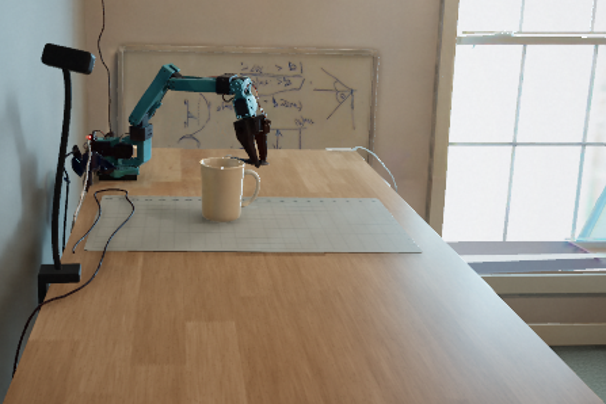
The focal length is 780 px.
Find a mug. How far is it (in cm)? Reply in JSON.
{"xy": [216, 185], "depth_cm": 134.1}
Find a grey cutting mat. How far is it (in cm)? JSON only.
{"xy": [369, 236], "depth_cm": 130.5}
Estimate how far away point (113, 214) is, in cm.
139.0
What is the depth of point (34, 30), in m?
1.60
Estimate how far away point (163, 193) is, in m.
1.54
